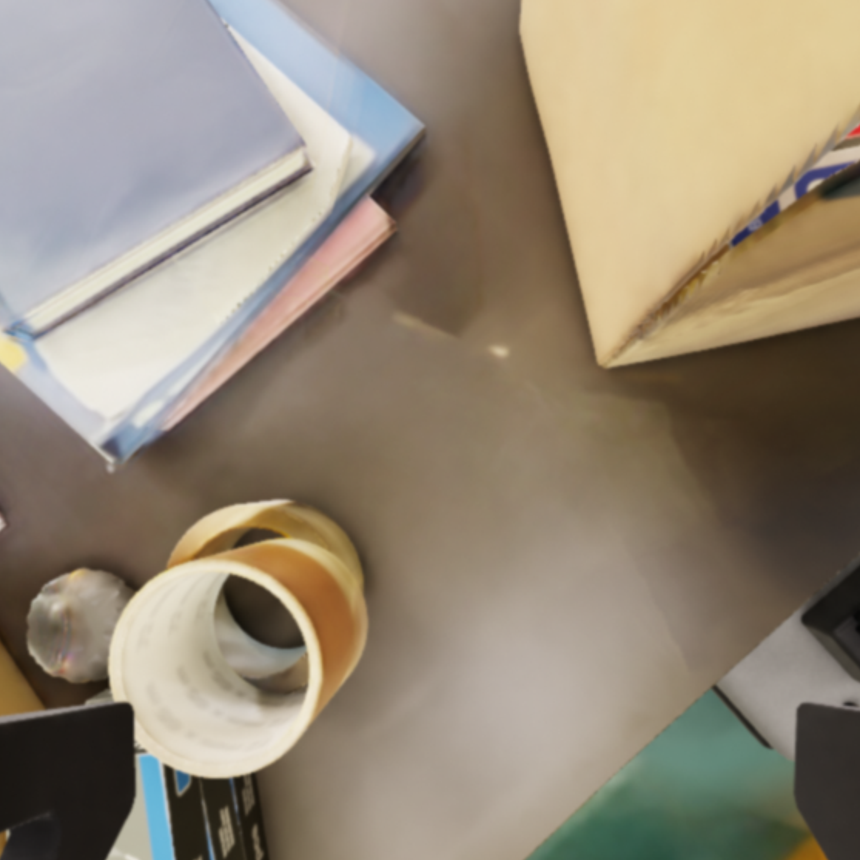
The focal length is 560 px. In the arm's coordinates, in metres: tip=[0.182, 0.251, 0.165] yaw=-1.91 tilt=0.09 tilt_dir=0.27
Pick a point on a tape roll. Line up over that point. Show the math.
Tape roll: at (174, 694)
Where the gripper would land: (471, 534)
Error right in the image ≈ -0.131 m
Error up in the image ≈ -0.061 m
Image right, in the arm's axes = (cos(yaw), sin(yaw)) = (cos(-1.91), sin(-1.91)) = (-0.333, -0.943)
Image up, in the arm's axes = (-sin(yaw), cos(yaw)) = (0.943, -0.333)
Move = error right · image right + error up · image up = -0.131 · (-0.333, -0.943) + (-0.061) · (0.943, -0.333) = (-0.014, 0.144) m
Target = tip + move = (0.182, 0.251) + (-0.014, 0.144) = (0.168, 0.395) m
Length of the move = √((-0.014)² + 0.144²) = 0.145 m
Already lined up (within 0.02 m)? 0.145 ≥ 0.02, so no
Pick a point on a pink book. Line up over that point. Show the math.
Pink book: at (285, 309)
Where the gripper would land: (471, 534)
Error right in the image ≈ -0.111 m
Error up in the image ≈ 0.135 m
Image right, in the arm's axes = (cos(yaw), sin(yaw)) = (cos(-1.91), sin(-1.91)) = (-0.333, -0.943)
Image up, in the arm's axes = (-sin(yaw), cos(yaw)) = (0.943, -0.333)
Move = error right · image right + error up · image up = -0.111 · (-0.333, -0.943) + 0.135 · (0.943, -0.333) = (0.164, 0.060) m
Target = tip + move = (0.182, 0.251) + (0.164, 0.060) = (0.346, 0.311) m
Length of the move = √(0.164² + 0.060²) = 0.175 m
Already lined up (within 0.02 m)? 0.175 ≥ 0.02, so no
